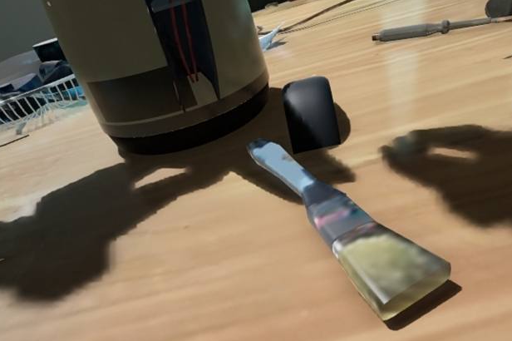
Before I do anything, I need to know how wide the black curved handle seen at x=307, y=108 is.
Maybe 3 cm.
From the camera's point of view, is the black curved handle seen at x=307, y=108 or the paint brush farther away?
The black curved handle is farther.
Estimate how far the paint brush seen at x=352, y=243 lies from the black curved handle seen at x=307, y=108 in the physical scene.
12 cm or so.
